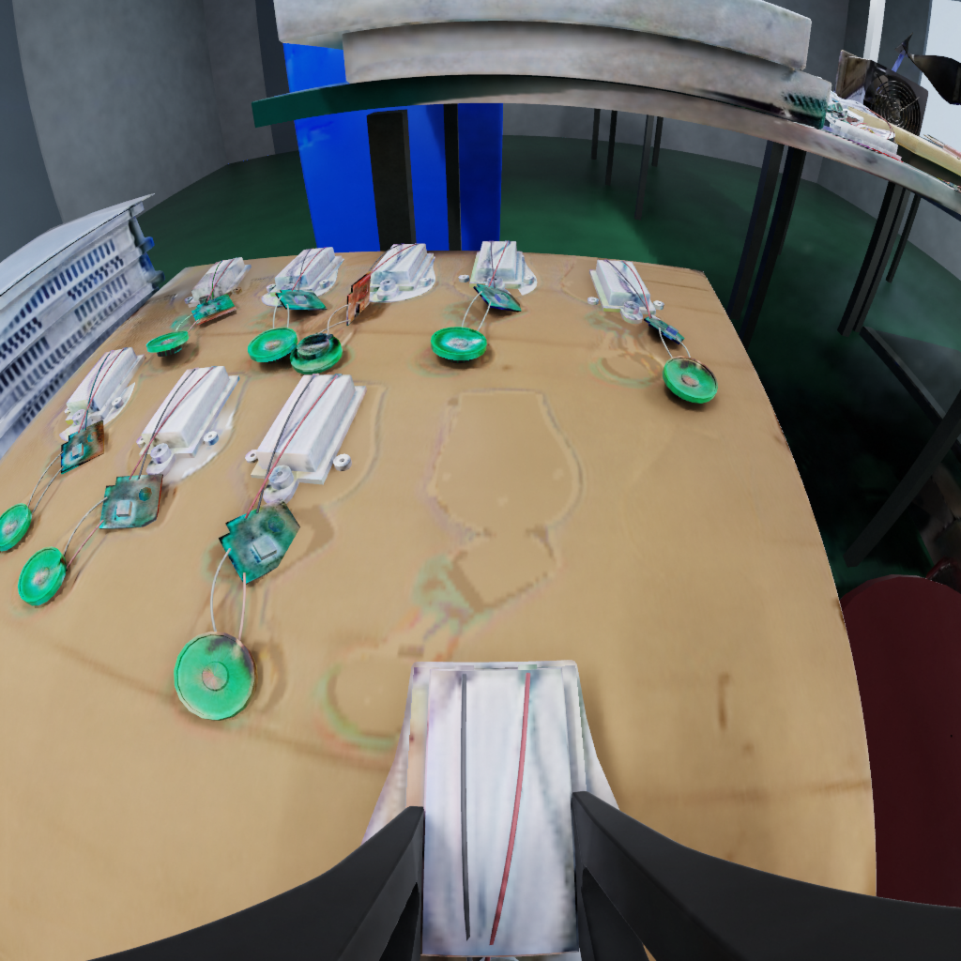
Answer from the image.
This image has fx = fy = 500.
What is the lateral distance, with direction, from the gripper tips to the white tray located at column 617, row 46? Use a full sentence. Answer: The left/right displacement of the white tray located at column 617, row 46 relative to the tool tip is 0.086 meters to the right.
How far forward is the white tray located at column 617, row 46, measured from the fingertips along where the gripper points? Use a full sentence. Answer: Looking down the gripper's axis, the fingertips are behind the white tray located at column 617, row 46 by 0.156 meters.
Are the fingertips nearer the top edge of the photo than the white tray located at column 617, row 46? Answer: No.
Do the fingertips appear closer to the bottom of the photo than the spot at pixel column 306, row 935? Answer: No.
